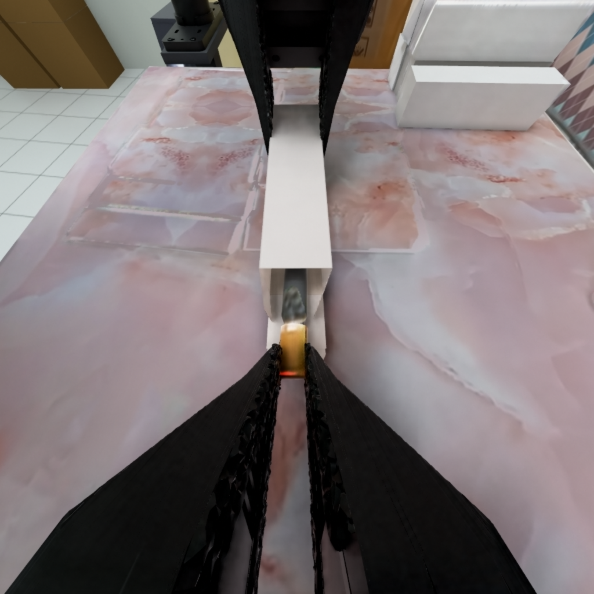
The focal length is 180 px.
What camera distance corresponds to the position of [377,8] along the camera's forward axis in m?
0.300

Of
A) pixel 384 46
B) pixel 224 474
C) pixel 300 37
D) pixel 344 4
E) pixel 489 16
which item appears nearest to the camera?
pixel 224 474

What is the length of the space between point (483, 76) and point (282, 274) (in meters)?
0.328

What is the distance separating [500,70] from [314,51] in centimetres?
24.5

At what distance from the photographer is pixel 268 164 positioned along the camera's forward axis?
0.128 meters

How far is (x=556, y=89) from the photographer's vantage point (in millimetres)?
199

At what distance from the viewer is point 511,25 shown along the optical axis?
195 millimetres

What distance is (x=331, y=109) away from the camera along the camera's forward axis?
0.418 ft

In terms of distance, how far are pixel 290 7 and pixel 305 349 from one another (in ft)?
0.673

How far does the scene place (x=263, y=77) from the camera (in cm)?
11.7

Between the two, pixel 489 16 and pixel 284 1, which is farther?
pixel 489 16

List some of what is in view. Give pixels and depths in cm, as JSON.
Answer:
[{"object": "white box", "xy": [510, 103], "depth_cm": 21.2}]

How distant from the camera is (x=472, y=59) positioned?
21.7 centimetres

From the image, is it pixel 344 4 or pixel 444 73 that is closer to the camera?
pixel 344 4

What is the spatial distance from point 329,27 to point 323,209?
0.106 m

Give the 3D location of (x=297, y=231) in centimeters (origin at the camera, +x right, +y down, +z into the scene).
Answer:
(0.1, -3.9, 10.7)

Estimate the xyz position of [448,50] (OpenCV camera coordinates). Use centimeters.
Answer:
(17.9, -29.2, 21.2)

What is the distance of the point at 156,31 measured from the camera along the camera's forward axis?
2.403ft
